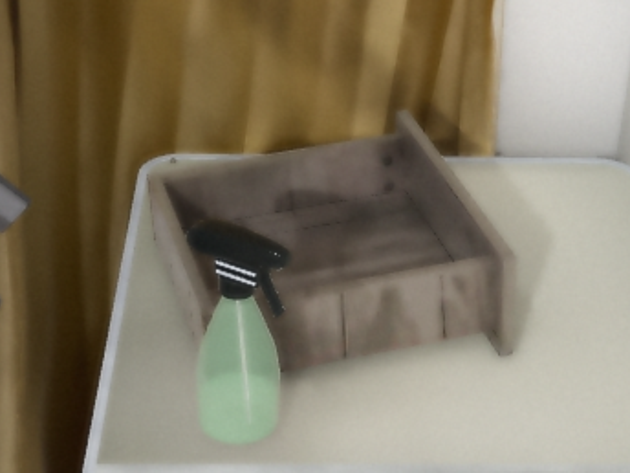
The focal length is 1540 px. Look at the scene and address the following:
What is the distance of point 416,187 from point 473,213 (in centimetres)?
17.3

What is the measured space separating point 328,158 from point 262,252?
418 mm

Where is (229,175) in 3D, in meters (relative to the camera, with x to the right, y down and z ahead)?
(-0.092, -0.066, 1.669)

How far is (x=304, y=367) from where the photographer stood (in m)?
1.484

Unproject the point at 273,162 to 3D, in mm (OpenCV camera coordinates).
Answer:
(-44, -80, 1676)

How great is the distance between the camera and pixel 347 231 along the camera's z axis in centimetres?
166.8

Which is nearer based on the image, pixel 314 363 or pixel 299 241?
pixel 314 363

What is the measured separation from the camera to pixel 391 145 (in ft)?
5.598

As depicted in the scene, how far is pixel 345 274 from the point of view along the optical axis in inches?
62.84

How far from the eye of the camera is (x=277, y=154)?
1681 millimetres

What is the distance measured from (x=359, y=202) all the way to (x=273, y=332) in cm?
30.9

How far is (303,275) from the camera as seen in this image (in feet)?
5.237

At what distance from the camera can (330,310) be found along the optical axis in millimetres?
1458

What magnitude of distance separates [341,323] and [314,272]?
0.466 ft

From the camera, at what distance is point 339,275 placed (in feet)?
5.228

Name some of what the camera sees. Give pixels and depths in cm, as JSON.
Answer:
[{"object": "green spray bottle", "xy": [220, 373], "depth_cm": 134.5}]
